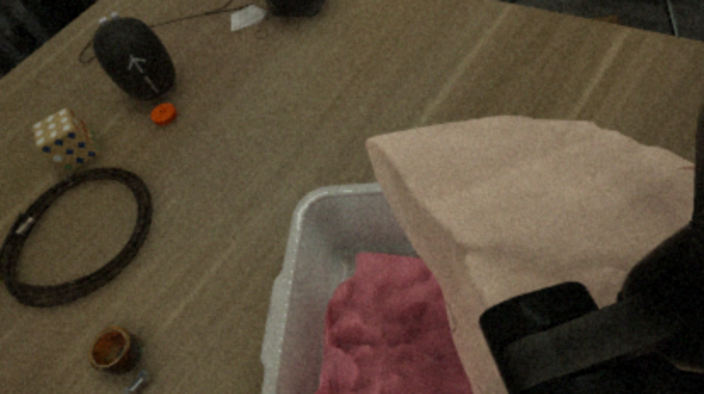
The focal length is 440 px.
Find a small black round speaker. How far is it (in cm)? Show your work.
Position in the image: (143, 50)
Edges: (115, 82), (152, 30)
Size in the image = √((152 − 115)² + (82 − 30)²) = 64 px
Real size ≈ 9.3 cm
Distance from the camera = focal length × real size / size in the image = 440 × 9.3 / 64 = 63.9 cm
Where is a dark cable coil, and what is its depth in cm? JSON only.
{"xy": [24, 226], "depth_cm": 59.7}
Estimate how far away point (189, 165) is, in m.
0.610
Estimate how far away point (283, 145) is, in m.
0.593
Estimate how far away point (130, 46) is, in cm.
61.4
